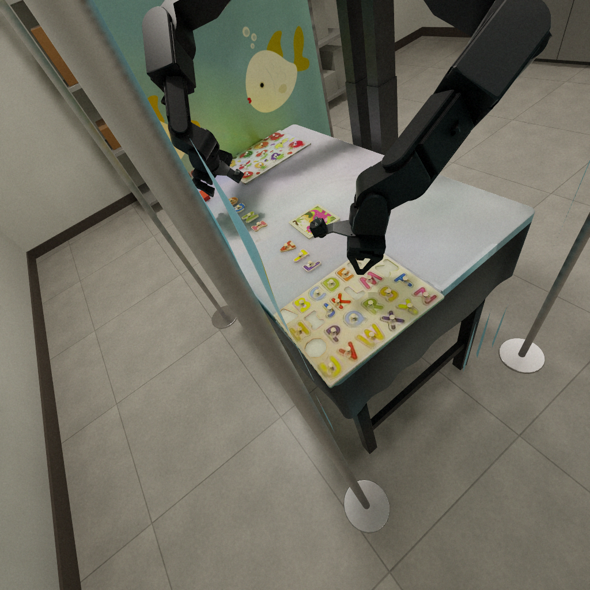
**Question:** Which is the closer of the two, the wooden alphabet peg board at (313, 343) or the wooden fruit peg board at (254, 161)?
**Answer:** The wooden alphabet peg board.

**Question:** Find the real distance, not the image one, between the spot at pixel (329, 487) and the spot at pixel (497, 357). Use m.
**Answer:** 0.806m.

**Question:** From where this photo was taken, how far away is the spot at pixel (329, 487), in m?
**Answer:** 1.150m.

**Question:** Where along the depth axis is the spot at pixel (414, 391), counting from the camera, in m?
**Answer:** 1.112m.

